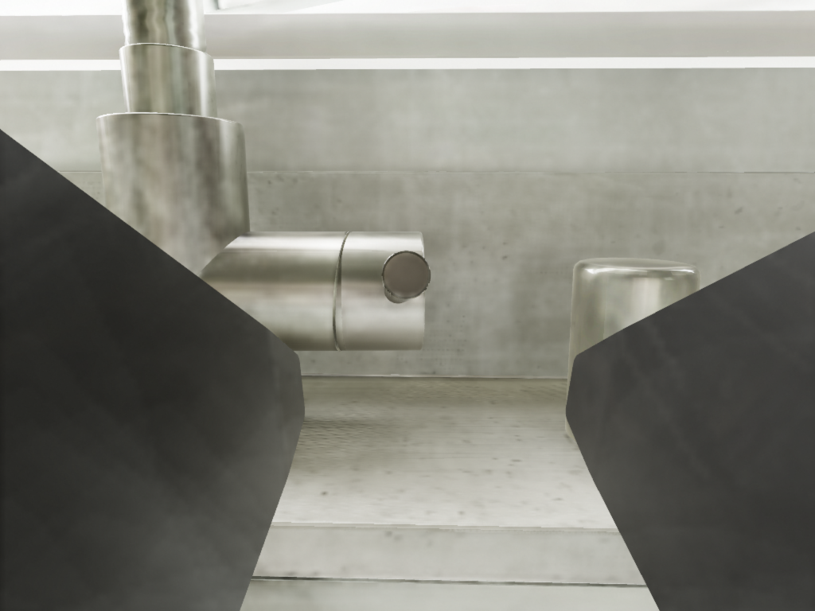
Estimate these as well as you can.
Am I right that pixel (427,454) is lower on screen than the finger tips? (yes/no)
Yes.
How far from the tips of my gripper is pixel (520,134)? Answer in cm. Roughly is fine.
The fingertips are 19 cm from pixel (520,134).
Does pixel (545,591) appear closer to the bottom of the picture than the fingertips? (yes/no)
Yes.
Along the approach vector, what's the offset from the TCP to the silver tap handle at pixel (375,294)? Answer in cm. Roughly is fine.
9 cm along the approach axis.
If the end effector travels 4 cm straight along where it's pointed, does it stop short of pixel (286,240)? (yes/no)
yes
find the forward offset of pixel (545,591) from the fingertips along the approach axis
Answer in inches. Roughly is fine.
Pixel (545,591) is 1 in ahead.
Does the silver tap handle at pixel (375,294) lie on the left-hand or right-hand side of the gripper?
Left, no doubt.
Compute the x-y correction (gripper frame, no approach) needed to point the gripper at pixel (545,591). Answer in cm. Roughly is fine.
Move 4 cm right and 9 cm down.
